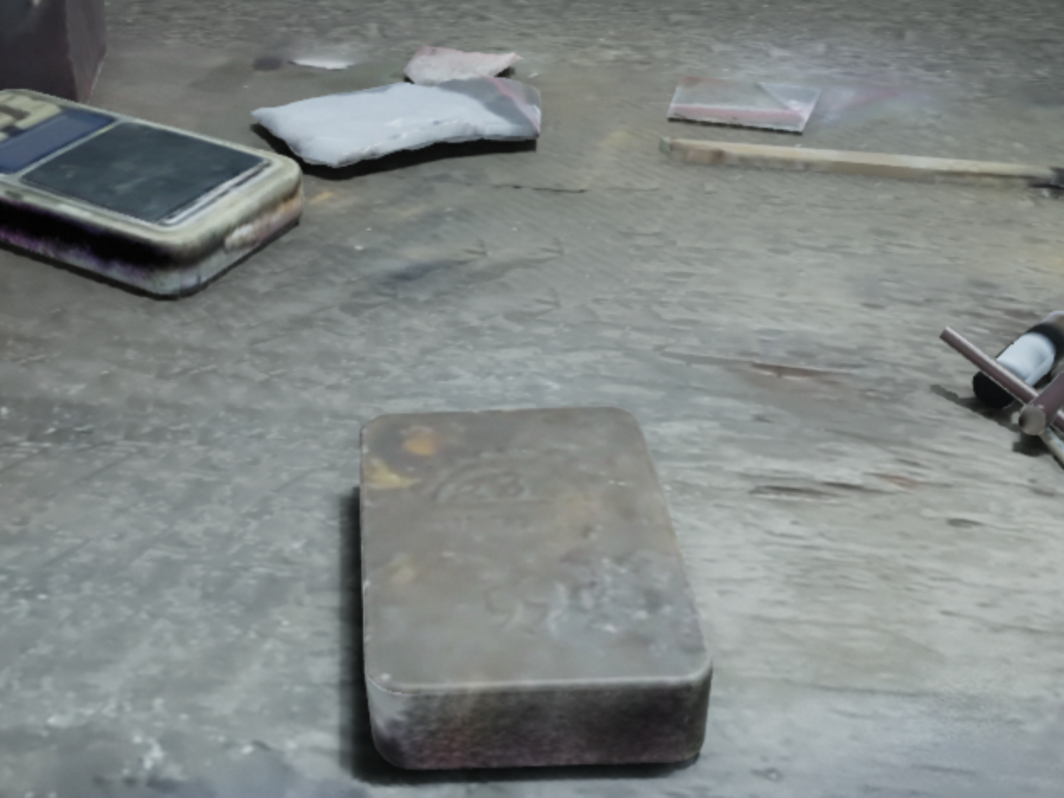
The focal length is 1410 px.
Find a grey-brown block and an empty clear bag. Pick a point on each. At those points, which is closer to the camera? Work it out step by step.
Grey-brown block: pixel (483, 635), depth ≈ 25.2 cm
Empty clear bag: pixel (755, 105), depth ≈ 51.1 cm
Depths: 25.2 < 51.1
Answer: grey-brown block
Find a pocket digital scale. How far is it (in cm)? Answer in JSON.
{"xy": [153, 219], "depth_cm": 39.1}
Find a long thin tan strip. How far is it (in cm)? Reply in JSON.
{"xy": [1029, 178], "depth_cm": 45.7}
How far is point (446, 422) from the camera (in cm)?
30.7
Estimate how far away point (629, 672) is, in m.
0.245
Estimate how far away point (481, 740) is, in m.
0.248
